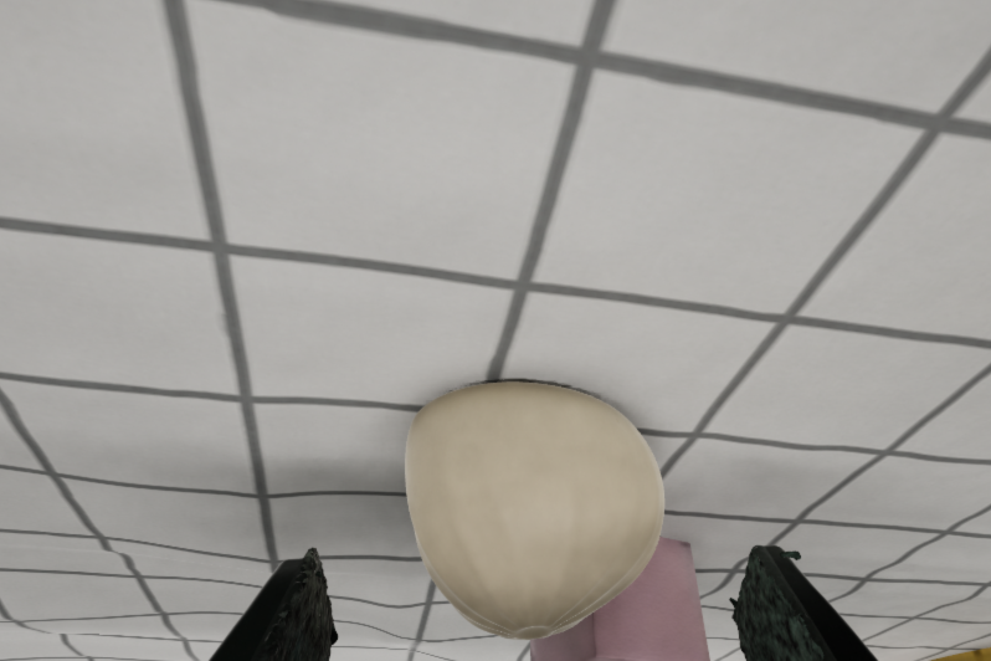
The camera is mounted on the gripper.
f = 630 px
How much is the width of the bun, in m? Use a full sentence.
The real width of the bun is roughly 0.047 metres.
